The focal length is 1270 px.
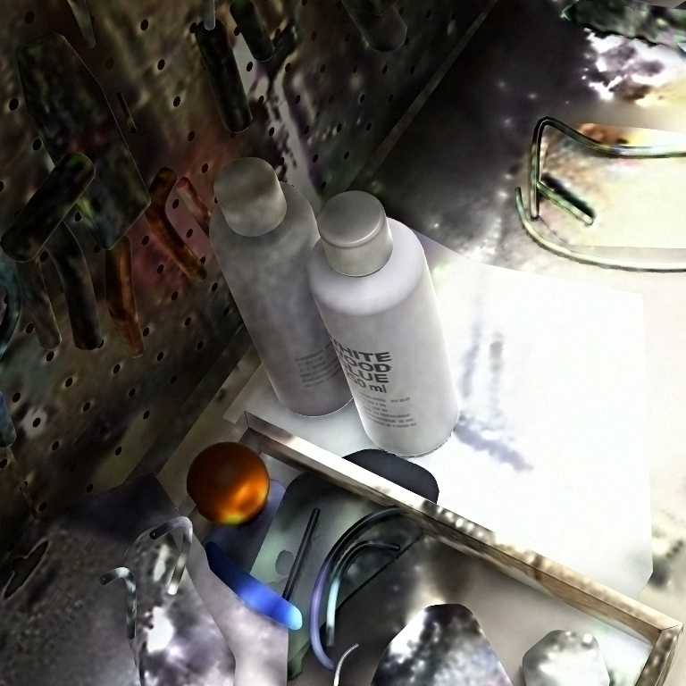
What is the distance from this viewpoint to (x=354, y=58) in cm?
73.7

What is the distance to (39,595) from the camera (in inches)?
23.36

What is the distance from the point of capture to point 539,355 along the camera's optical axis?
677 mm

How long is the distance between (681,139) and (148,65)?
317 mm

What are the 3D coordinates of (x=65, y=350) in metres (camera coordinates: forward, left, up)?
(0.619, 0.135, -0.004)

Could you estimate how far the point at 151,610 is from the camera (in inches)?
22.72

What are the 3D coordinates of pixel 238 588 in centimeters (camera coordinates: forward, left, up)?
(58.0, 4.7, -11.2)

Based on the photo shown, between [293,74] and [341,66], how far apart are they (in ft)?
0.160

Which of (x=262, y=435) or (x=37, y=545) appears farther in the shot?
(x=262, y=435)

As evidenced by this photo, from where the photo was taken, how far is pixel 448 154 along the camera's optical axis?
757mm

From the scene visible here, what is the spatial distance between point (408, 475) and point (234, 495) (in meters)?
0.088

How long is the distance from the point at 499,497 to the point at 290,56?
0.257 meters

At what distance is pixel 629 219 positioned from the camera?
0.702 m

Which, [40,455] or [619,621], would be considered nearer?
[619,621]

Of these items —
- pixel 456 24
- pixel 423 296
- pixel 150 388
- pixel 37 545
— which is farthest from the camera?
pixel 456 24

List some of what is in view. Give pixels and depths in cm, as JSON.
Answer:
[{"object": "orange ball", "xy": [222, 478], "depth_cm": 62.2}, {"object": "white glue bottle", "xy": [368, 338], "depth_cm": 55.6}]

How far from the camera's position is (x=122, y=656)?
57.6 cm

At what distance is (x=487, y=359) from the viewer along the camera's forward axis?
0.682 m
